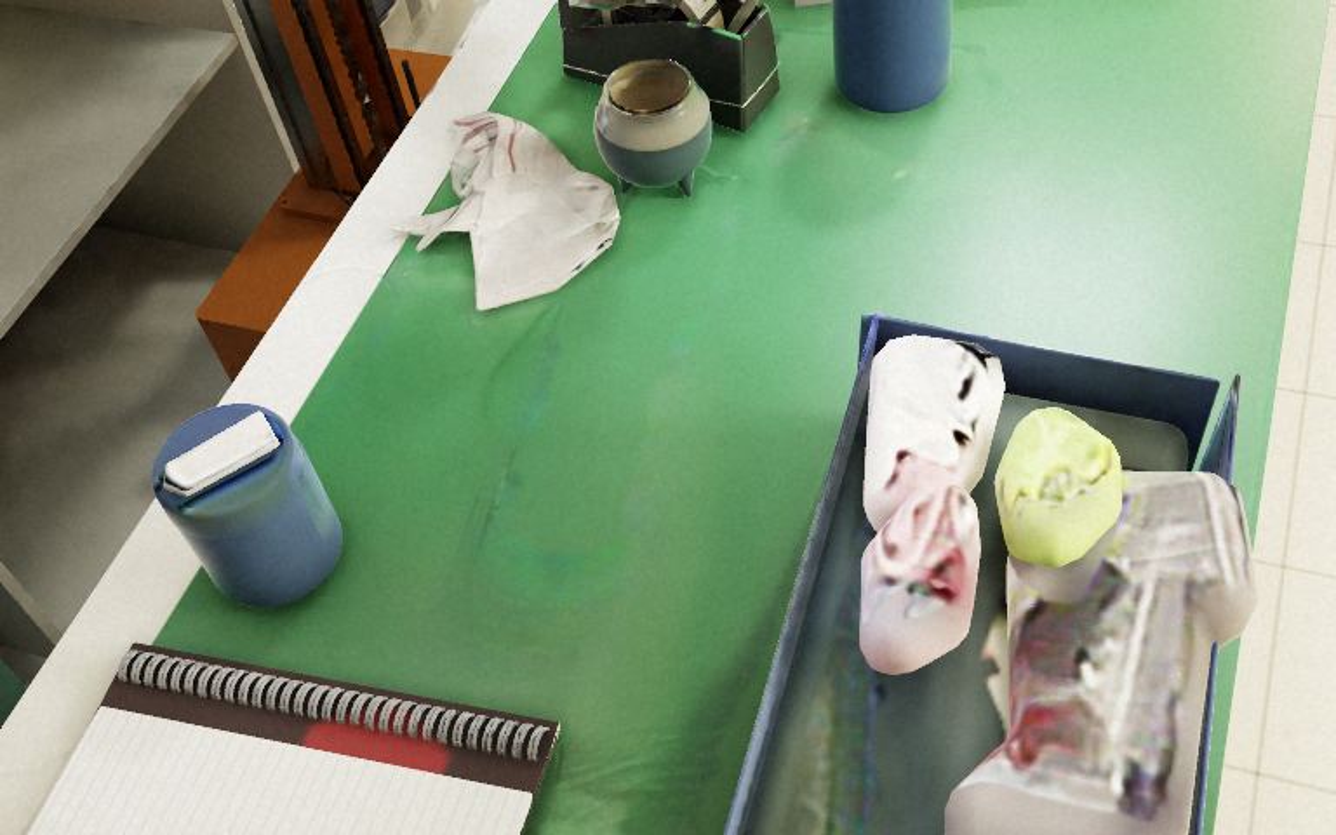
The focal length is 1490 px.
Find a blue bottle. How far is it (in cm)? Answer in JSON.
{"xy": [305, 561], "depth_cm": 85.3}
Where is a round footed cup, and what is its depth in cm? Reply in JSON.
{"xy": [658, 98], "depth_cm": 104.5}
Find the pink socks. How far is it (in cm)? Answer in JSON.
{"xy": [912, 609], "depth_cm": 67.6}
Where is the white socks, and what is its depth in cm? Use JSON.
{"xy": [908, 378], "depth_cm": 78.2}
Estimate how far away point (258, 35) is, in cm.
187.9
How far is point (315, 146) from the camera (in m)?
2.005
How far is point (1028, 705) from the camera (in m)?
0.664
